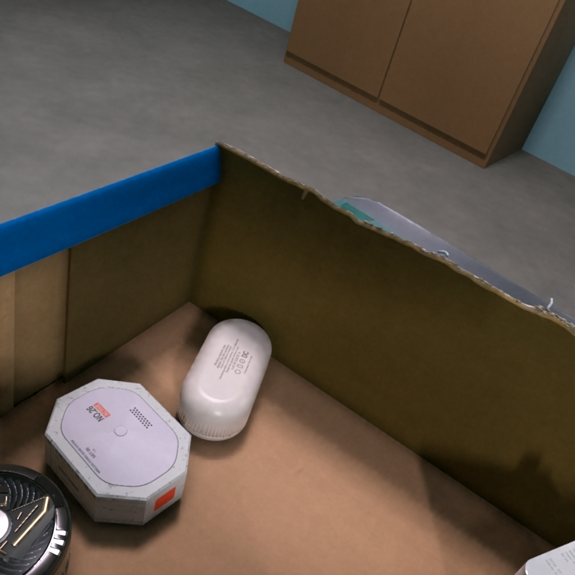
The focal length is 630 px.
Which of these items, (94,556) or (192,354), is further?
(192,354)

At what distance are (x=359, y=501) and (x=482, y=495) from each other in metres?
0.070

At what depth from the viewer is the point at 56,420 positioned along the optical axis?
28.0cm

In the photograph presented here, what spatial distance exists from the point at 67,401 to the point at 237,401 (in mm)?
80

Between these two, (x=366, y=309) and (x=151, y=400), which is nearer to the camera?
(x=151, y=400)

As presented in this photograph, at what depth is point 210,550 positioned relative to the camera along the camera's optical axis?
27.4 centimetres

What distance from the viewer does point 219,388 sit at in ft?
1.028

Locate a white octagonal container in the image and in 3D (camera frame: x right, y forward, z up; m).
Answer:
[106,428], at (-0.081, 0.281, -0.063)

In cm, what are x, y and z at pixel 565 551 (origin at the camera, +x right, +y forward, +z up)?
(10.9, 24.4, -10.3)

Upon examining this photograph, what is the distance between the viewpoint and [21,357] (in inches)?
11.47

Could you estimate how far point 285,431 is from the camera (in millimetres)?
335

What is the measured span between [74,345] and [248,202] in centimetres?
11.7

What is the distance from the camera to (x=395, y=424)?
1.134 ft

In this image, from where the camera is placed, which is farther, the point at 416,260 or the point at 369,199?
the point at 369,199

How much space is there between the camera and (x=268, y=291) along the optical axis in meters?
0.358

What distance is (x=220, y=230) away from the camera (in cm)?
36.0

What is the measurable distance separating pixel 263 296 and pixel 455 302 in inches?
4.50

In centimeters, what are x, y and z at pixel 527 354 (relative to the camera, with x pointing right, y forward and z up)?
(11.0, 28.7, -3.0)
